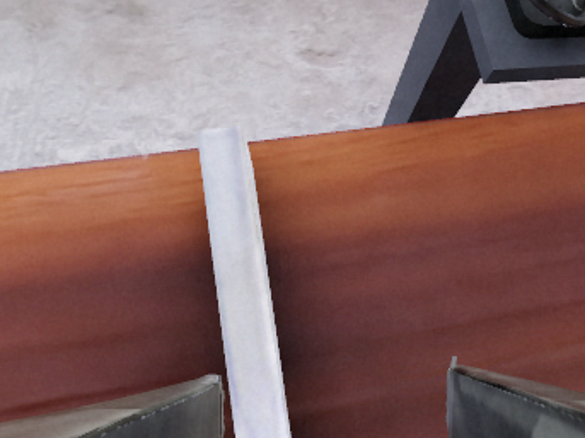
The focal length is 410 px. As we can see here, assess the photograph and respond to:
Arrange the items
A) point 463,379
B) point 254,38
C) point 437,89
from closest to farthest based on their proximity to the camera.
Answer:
point 463,379 → point 437,89 → point 254,38

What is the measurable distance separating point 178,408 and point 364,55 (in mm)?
1372

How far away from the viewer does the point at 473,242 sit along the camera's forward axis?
168mm

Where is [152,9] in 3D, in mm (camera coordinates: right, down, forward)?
(-432, -668, 1347)

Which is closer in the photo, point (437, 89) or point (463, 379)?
point (463, 379)

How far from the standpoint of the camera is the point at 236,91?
1245 mm

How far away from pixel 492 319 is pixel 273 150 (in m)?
0.117

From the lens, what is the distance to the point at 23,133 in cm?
119.9

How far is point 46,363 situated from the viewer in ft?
0.516

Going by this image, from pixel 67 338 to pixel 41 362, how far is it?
0.44 inches

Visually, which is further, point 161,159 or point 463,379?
point 161,159

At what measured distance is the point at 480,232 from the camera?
0.557 ft

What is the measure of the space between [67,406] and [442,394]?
5.41 inches

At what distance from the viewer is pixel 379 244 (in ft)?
0.554

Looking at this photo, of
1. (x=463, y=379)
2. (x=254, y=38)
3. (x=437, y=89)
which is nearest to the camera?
(x=463, y=379)

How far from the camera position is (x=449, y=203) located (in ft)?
0.570

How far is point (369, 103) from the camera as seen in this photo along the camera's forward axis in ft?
4.041

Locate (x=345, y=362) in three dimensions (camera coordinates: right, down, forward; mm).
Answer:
(22, 55, 155)

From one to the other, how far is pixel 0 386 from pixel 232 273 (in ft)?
0.313

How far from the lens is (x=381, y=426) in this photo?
0.487 feet

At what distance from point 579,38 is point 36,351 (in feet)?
0.980

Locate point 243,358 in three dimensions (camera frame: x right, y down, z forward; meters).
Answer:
(-0.015, 0.045, 0.132)
